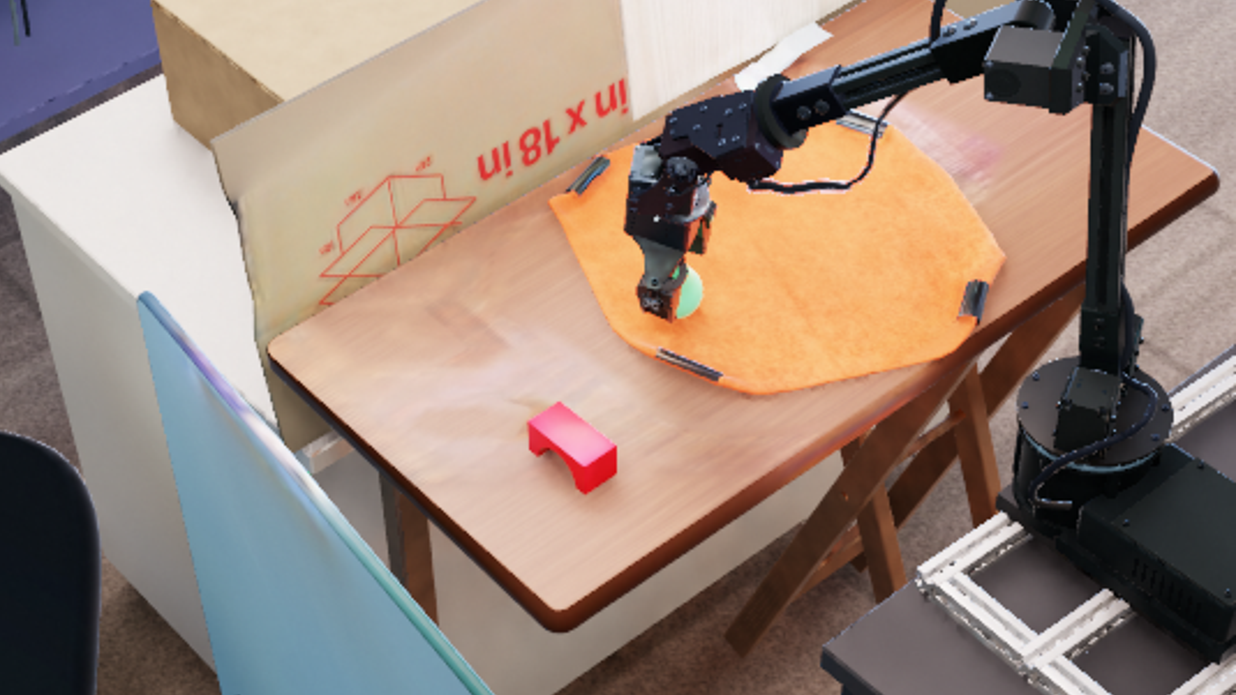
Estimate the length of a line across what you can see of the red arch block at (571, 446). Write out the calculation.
True span ≈ 6.7 cm
Edges: (534, 415), (609, 478)
Apparent span = √((609 − 534)² + (478 − 415)²) = 98 px
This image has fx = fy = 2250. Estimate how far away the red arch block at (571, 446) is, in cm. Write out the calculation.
Depth = focal length × true span ÷ apparent span = 2250 × 6.7 ÷ 98 = 153.8 cm
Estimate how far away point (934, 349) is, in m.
1.588
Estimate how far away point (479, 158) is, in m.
1.694
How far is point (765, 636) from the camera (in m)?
2.302
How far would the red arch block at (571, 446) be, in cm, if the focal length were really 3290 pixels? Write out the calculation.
Depth = focal length × true span ÷ apparent span = 3290 × 6.7 ÷ 98 = 224.9 cm
